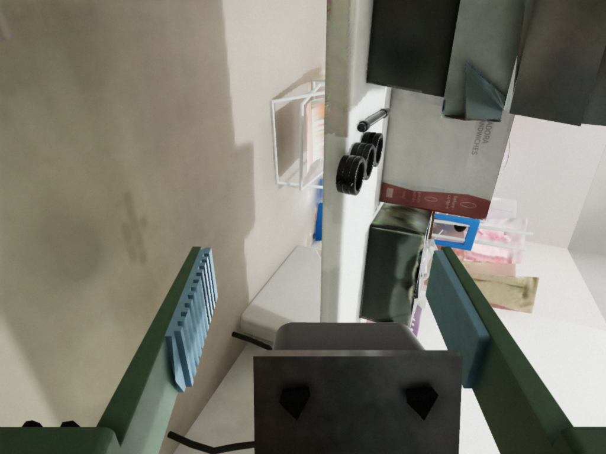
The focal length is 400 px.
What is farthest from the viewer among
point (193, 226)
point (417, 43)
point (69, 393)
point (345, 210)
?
point (193, 226)

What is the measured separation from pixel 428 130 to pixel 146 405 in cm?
84.0

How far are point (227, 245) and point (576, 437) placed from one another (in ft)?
5.517

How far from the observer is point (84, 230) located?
1027 millimetres

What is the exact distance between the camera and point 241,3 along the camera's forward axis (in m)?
1.470

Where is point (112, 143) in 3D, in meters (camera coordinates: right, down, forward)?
(-0.503, -0.221, 1.054)

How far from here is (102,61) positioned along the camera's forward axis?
0.980 meters

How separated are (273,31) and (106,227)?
113.3cm

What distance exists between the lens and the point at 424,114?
2.731ft

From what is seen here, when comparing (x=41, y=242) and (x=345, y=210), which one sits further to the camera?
(x=41, y=242)

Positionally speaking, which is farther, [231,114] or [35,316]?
[231,114]

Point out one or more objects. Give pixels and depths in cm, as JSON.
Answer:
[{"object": "dark rod", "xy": [382, 114], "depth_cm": 74.2}]

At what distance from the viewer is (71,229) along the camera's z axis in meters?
0.991

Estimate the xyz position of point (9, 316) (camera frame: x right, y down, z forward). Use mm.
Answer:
(-652, 199, 889)

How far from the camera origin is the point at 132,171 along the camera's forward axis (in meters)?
1.140

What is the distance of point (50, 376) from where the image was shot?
40.04 inches

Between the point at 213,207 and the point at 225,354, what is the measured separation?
764mm

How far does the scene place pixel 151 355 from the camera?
0.349ft
